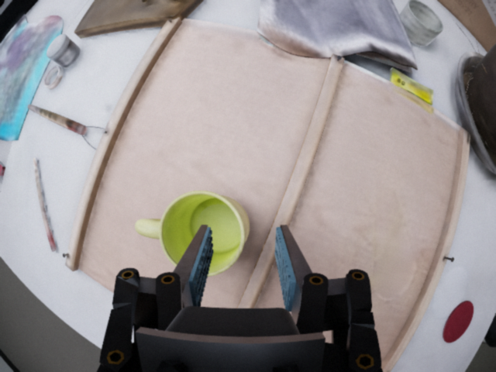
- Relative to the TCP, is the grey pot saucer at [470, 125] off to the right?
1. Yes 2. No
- 1. Yes
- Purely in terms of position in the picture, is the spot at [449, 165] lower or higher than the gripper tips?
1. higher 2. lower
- 1. higher
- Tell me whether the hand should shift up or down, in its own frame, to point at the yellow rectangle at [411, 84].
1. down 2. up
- 2. up
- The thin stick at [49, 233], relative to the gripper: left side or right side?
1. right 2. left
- 2. left
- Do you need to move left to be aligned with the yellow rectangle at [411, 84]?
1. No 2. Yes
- 1. No
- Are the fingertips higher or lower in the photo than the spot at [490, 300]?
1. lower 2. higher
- 2. higher
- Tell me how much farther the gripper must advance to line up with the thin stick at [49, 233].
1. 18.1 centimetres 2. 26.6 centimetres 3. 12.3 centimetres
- 3. 12.3 centimetres
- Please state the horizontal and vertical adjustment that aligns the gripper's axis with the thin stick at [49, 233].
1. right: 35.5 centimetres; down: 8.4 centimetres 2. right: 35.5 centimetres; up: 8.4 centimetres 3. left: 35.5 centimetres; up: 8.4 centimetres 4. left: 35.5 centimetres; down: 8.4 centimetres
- 4. left: 35.5 centimetres; down: 8.4 centimetres
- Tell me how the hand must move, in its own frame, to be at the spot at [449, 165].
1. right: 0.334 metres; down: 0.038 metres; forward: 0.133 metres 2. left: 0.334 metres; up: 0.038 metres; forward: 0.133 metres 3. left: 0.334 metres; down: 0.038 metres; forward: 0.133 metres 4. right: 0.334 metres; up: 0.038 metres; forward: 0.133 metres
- 4. right: 0.334 metres; up: 0.038 metres; forward: 0.133 metres
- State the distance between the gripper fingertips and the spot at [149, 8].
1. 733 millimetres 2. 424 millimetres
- 2. 424 millimetres
